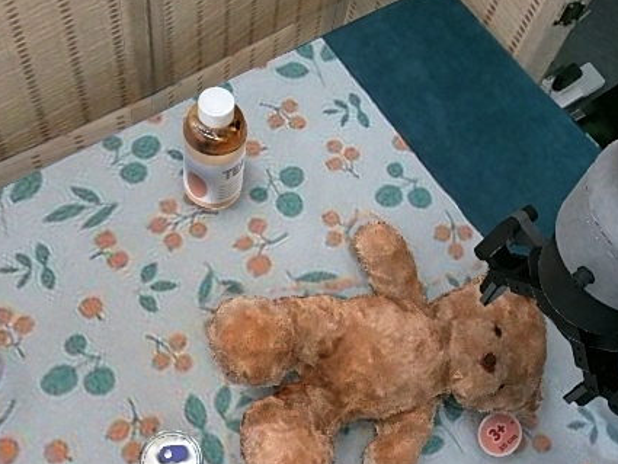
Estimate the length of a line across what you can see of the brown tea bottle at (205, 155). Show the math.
True size ≈ 6.6 cm
Opposite edges: (183, 155), (244, 155)
Apparent size = 244 − 183 = 61 px
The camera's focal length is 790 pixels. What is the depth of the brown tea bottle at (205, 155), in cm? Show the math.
Depth = focal length × true size ÷ apparent size = 790 × 6.6 ÷ 61 = 85.5 cm
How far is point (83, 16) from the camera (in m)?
0.987
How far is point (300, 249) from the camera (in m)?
0.931
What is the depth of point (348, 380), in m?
0.800
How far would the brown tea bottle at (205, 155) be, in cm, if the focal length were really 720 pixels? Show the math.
Depth = focal length × true size ÷ apparent size = 720 × 6.6 ÷ 61 = 77.9 cm
